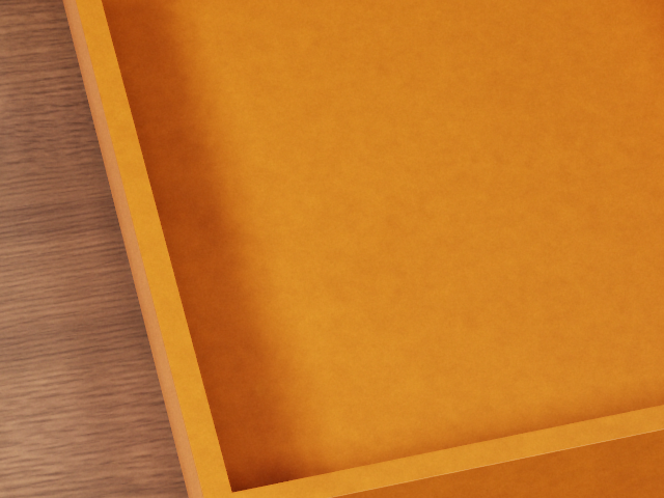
camera depth of the point at (x=260, y=367): 31 in
depth at the point at (x=32, y=467): 30 in
measured depth of the point at (x=457, y=322): 31 in
the point at (x=11, y=331) camera depth: 31 in
depth of the point at (x=516, y=158): 33 in
range to the point at (x=582, y=389): 31 in
the point at (x=205, y=191) depth estimate: 32 in
